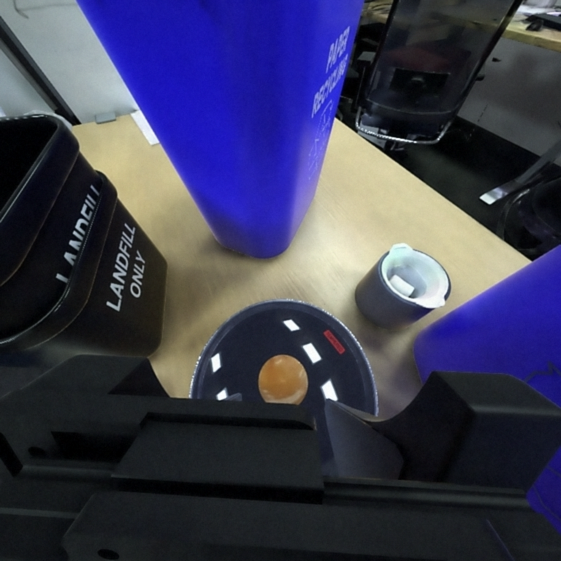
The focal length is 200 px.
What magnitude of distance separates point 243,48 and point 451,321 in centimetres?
29.0

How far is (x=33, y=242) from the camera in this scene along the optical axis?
128mm

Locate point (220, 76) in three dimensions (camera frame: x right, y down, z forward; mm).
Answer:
(-41, -139, 134)

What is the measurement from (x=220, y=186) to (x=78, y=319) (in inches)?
7.09

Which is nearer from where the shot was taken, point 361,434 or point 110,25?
point 361,434

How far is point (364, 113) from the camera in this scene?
131.2 cm

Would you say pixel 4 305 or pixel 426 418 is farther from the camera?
pixel 4 305

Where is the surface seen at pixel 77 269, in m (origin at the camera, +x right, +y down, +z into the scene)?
(-0.155, -0.008, 0.151)

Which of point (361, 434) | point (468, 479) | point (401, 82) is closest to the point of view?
point (468, 479)

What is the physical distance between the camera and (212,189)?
238 mm

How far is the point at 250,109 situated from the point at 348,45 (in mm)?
182

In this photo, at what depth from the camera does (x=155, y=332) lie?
255 mm

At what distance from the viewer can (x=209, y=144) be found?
18.5 centimetres

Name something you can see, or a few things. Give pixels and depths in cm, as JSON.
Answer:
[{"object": "black bin", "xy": [109, 321], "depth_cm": 18.2}, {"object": "dark grey cup", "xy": [369, 296], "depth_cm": 27.0}, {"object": "white cup insert", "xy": [421, 269], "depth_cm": 26.3}]

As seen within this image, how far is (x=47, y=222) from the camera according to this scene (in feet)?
0.457

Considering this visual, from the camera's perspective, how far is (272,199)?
0.231 m

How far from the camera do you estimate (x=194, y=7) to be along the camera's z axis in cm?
11.1

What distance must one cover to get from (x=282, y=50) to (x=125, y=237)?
225 millimetres
